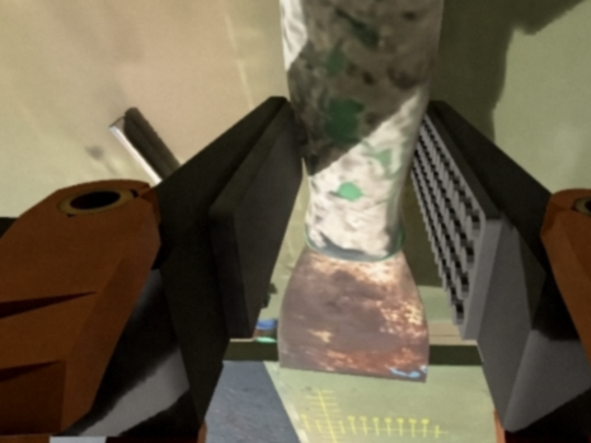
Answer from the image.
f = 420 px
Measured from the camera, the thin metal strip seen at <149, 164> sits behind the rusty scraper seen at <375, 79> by 11 cm.
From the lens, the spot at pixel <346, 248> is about 12 cm away.
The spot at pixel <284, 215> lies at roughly 9 cm from the camera.
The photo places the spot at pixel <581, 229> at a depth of 3 cm.
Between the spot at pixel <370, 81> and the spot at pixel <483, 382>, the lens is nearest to the spot at pixel <370, 81>.
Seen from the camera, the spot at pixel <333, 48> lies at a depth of 8 cm.
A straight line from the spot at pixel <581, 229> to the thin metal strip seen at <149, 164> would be 18 cm long.
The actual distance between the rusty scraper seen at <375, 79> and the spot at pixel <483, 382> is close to 26 cm.
